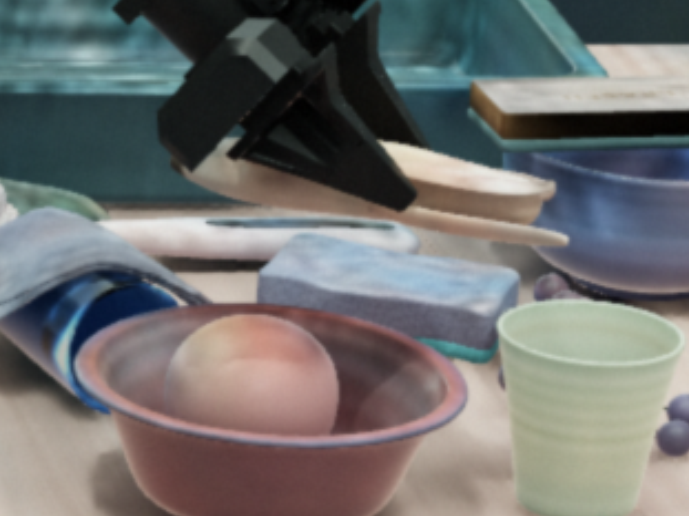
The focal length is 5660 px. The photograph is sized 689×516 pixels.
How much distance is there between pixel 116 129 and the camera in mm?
2707

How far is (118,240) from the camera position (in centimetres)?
248.5

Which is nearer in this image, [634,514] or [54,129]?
[634,514]

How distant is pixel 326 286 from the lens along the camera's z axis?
256.7 centimetres

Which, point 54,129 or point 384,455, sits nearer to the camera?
point 384,455

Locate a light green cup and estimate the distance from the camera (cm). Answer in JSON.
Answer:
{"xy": [588, 421], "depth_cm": 235.2}

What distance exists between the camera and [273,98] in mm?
2315

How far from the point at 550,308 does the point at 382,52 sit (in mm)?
594

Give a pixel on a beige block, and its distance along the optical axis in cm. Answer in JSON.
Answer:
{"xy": [608, 105], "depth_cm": 263.6}

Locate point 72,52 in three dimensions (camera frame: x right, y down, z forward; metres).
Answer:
(-0.142, -0.107, 2.946)

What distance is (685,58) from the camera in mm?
3038

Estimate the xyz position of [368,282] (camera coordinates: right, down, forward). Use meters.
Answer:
(0.011, 0.011, 2.575)

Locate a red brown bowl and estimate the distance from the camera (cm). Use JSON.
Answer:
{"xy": [178, 461], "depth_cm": 230.8}

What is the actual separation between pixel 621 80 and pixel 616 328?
28.9cm

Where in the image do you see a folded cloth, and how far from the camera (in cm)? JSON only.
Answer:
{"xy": [32, 253], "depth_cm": 248.0}

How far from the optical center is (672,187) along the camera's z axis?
8.522 ft

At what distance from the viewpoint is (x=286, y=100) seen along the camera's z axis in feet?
7.59

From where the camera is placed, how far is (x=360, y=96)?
238.8 cm

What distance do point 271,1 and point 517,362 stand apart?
182 millimetres

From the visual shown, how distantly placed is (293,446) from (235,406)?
70mm
